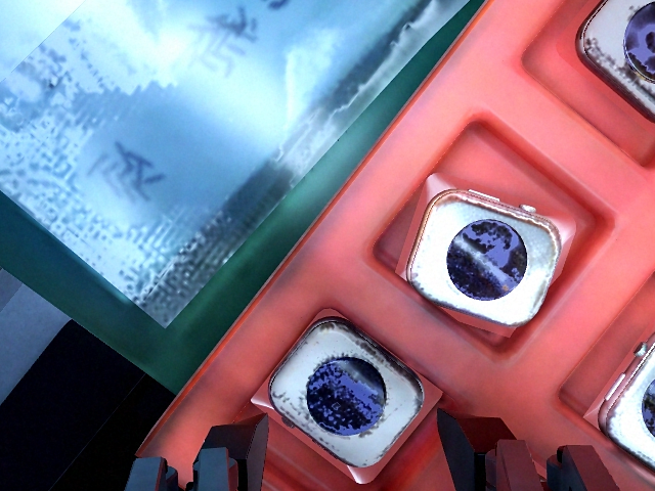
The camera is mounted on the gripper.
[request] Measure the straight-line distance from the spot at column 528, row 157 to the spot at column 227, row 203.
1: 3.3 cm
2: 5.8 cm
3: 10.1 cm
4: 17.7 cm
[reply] 3
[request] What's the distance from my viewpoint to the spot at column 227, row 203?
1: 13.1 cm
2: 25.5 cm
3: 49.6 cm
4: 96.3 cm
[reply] 2
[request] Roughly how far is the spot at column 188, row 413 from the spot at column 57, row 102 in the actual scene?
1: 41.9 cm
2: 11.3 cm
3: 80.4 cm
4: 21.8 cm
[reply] 2
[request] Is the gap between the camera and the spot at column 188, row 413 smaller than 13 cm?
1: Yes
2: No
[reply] 2
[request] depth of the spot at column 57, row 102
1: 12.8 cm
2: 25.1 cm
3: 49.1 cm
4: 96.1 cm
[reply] 2
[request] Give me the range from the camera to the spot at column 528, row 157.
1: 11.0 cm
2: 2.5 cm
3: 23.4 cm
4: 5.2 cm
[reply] 3
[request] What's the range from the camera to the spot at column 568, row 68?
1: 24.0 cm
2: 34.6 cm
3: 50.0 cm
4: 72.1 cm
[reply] 1
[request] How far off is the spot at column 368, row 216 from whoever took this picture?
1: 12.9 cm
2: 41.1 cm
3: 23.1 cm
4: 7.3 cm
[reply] 3
